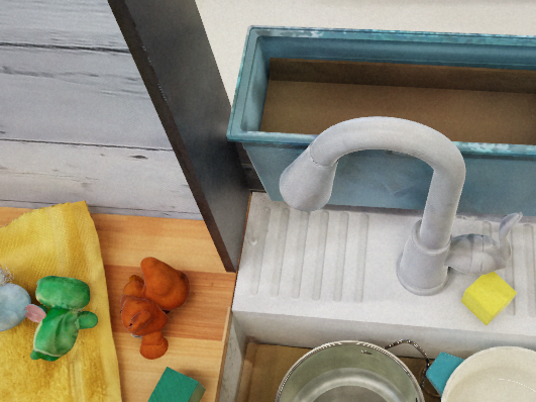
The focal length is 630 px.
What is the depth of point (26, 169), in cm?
53.6
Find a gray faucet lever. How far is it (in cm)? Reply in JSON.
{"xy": [468, 261], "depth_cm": 49.5}
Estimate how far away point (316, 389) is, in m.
0.609
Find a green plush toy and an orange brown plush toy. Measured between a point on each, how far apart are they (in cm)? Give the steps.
Green plush toy: pixel (57, 335), depth: about 50.9 cm
Orange brown plush toy: pixel (149, 305), depth: about 52.0 cm
Offset in the image plane: about 7.5 cm
Depth offset = 52.0 - 50.9 = 1.1 cm
Total distance = sqrt(offset in the image plane^2 + depth offset^2) = sqrt(7.5^2 + 1.1^2) = 7.6 cm
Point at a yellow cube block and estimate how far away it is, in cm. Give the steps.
Pixel: (483, 304)
Edge pixels: (472, 312), (503, 280)
Size in pixels = sqrt((503 - 472)^2 + (312 - 280)^2) = 45 px
Real size: about 3.8 cm
Distance = focal length * real size / size in pixels = 630 * 3.8 / 45 = 53.2 cm
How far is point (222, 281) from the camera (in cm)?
56.0
